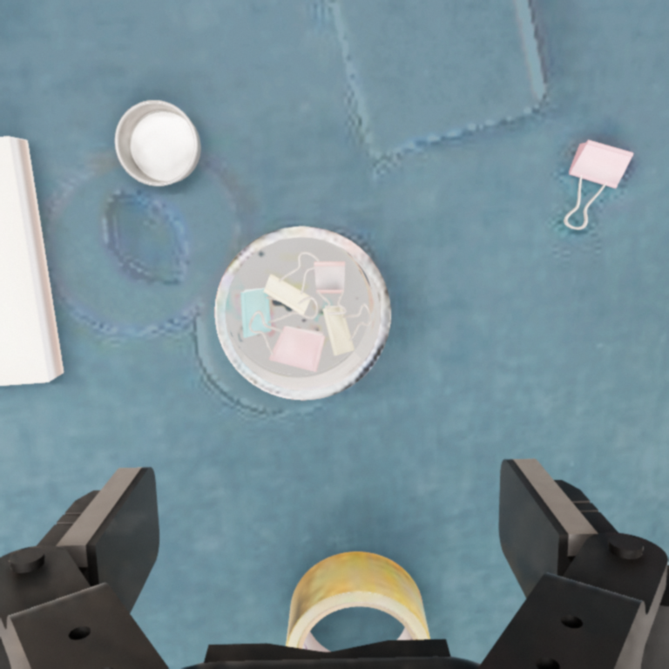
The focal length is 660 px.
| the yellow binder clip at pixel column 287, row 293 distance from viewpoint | 43.1 centimetres |
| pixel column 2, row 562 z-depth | 10.3 centimetres |
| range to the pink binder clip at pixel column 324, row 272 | 42.6 centimetres |
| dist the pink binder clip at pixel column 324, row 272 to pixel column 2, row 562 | 33.5 centimetres |
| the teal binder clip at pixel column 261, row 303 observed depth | 43.5 centimetres |
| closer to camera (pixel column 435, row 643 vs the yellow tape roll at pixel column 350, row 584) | Pixel column 435, row 643 |
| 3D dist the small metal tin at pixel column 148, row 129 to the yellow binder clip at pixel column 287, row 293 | 13.7 centimetres |
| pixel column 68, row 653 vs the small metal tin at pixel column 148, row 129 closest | Pixel column 68, row 653 |
